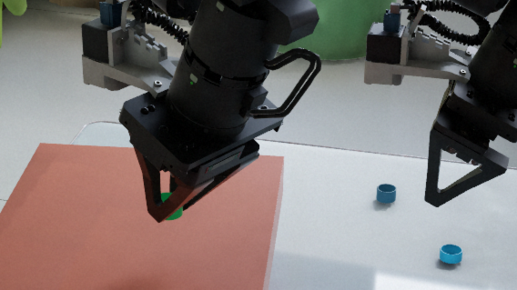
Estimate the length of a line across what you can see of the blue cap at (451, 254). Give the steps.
Physical size ≈ 2.0 cm
Opposite edges: (439, 254), (462, 254)
Size in pixels = 462 − 439 = 23 px
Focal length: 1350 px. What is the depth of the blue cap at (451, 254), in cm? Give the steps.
Distance = focal length × physical size ÷ size in pixels = 1350 × 2.0 ÷ 23 = 117.4 cm
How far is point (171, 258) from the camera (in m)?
0.978
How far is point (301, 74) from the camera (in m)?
2.666
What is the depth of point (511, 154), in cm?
235.2
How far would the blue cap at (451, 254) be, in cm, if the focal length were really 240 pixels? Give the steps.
Distance = focal length × physical size ÷ size in pixels = 240 × 2.0 ÷ 23 = 20.9 cm
